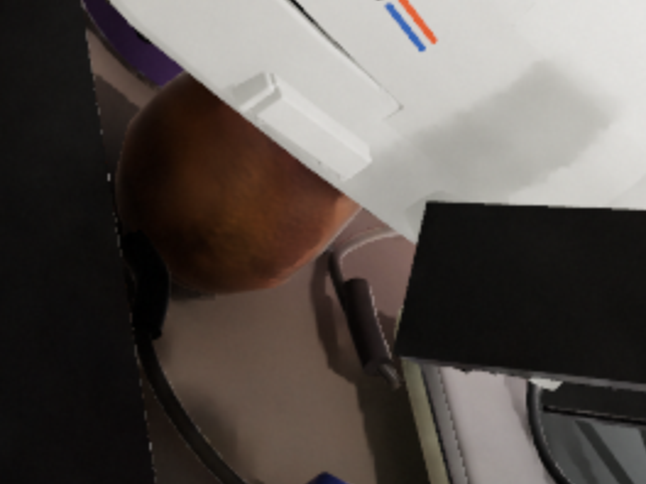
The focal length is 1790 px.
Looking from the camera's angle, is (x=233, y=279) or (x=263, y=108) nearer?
(x=263, y=108)

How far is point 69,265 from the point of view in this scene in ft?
1.213

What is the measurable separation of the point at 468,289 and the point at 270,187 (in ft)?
0.364

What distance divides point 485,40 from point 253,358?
164 mm

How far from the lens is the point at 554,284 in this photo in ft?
0.975

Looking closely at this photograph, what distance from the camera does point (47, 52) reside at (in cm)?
41.5

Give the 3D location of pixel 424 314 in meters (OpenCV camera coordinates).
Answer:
(0.018, 0.013, 0.314)

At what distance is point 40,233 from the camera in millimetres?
369

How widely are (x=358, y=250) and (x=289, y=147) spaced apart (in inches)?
8.25

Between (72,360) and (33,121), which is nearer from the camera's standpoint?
(72,360)

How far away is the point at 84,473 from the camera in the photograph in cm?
33.3

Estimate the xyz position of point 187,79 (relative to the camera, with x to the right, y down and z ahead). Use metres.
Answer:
(-0.032, -0.038, 0.425)

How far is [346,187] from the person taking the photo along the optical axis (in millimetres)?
323

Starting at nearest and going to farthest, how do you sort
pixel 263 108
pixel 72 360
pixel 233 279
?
pixel 263 108 < pixel 72 360 < pixel 233 279

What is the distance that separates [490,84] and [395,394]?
18.8 cm

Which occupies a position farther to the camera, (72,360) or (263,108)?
(72,360)

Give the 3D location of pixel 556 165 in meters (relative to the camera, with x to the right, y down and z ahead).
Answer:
(0.044, -0.014, 0.332)

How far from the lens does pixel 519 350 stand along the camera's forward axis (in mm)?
298

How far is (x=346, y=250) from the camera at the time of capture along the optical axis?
1.664 ft

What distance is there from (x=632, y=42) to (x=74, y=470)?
0.129m

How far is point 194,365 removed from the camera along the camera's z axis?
425 millimetres

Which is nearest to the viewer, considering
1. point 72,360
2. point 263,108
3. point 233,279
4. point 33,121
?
point 263,108

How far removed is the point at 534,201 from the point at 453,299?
1.53 inches
